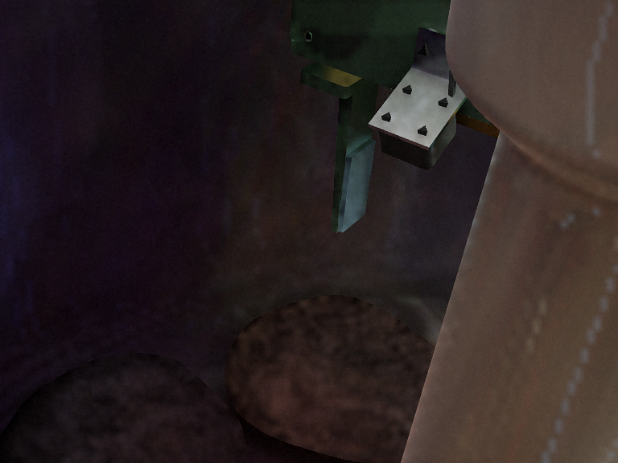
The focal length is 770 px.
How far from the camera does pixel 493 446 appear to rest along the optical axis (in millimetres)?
202

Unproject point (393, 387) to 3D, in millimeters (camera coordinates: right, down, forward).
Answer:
(47, 86, 426)

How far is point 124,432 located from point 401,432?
0.147m

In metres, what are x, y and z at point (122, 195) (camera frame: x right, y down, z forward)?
(-0.105, -0.020, 0.436)

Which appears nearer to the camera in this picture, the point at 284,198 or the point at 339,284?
the point at 284,198

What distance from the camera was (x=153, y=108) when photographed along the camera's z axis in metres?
0.418

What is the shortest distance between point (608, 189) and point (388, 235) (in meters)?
0.391

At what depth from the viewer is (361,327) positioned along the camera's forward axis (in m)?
0.470

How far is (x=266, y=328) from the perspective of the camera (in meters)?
0.463

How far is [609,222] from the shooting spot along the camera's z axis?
0.511 ft

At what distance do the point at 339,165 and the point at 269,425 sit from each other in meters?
0.149

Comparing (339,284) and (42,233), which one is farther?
(339,284)

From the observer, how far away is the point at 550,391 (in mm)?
183

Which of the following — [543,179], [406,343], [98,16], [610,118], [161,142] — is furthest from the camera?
[406,343]

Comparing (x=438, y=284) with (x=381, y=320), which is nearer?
(x=381, y=320)

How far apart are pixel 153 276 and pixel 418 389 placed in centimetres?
17.8

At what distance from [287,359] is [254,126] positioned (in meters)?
0.138

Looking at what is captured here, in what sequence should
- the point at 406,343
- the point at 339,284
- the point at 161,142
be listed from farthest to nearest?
the point at 339,284
the point at 406,343
the point at 161,142

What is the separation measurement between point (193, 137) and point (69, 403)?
0.539 ft

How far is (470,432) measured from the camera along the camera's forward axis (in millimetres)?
207

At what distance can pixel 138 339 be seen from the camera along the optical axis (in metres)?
0.484

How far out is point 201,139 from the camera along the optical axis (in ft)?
1.466

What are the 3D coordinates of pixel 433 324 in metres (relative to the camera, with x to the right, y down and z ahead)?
(0.085, 0.063, 0.527)
